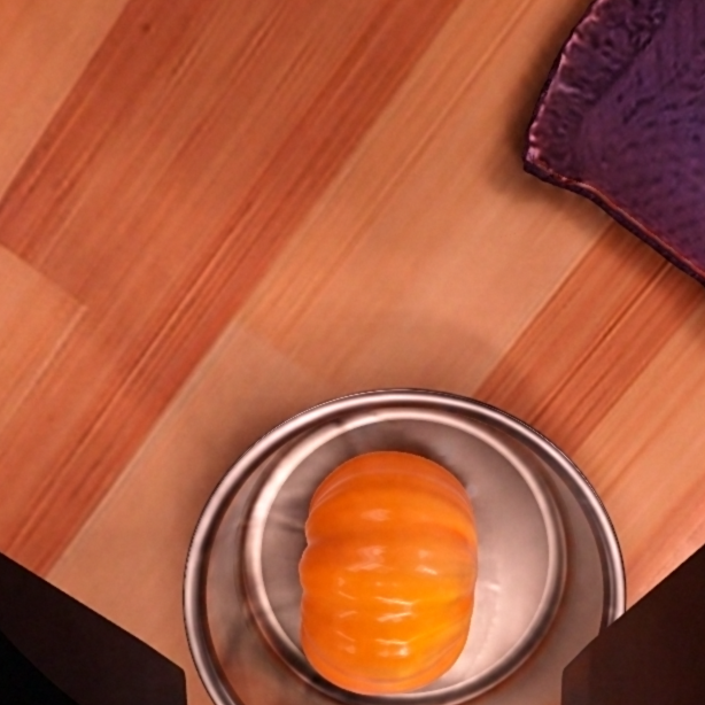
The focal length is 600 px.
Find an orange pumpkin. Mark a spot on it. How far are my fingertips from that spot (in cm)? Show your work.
Where the fingertips would meet: pixel (374, 698), depth ≈ 10.1 cm
Orange pumpkin: pixel (405, 619), depth ≈ 13.1 cm
Forward = object depth − fingertip depth = 13.1 − 10.1 = 3.0 cm
Right of the fingertips ≈ 0.5 cm
Down from the fingertips ≈ -0.4 cm
Straight-line distance = √(forward² + right² + down²) = √(3.0² + 0.5² + (-0.4)²) = 3.1 cm
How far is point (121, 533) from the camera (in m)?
0.160
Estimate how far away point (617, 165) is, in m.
0.139
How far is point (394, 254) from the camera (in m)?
0.150
